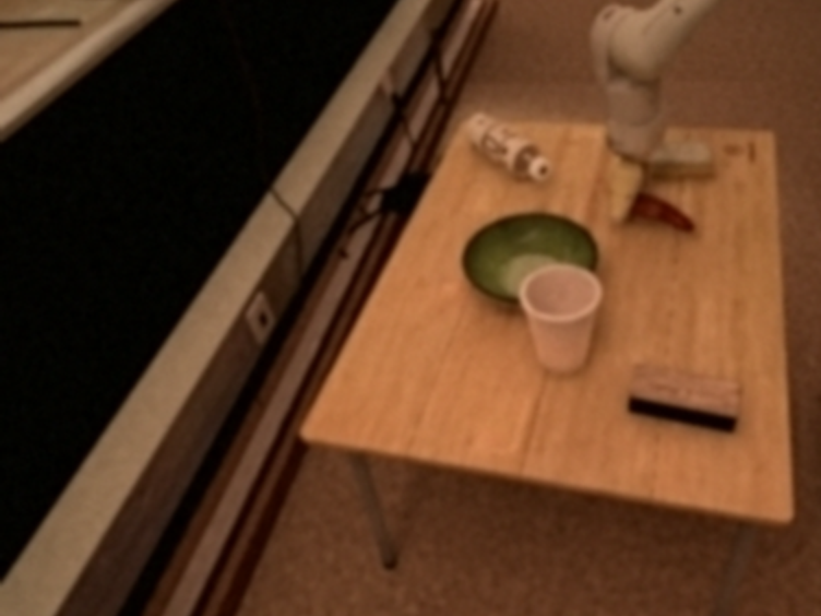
The breadth of the white plastic cup located at column 559, row 329 is about eight centimetres.
The maximum extent of the white plastic cup located at column 559, row 329 is roughly fifteen centimetres.
Checking the white plastic bottle located at column 519, row 161 against the white plastic cup located at column 559, row 329, the farther from the camera turns out to be the white plastic bottle.
